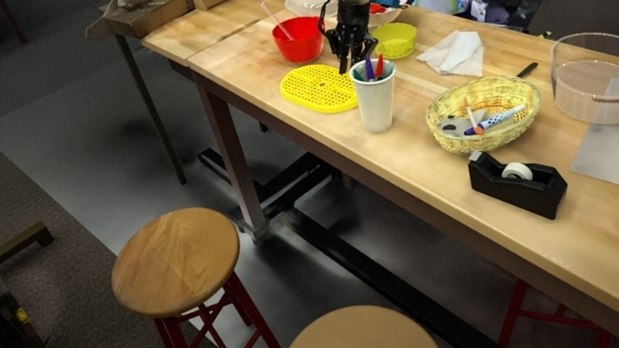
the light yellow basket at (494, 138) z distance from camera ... 89.1cm
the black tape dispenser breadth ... 7.3cm
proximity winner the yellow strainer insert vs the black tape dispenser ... the black tape dispenser
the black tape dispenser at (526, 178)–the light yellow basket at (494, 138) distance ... 11.5cm
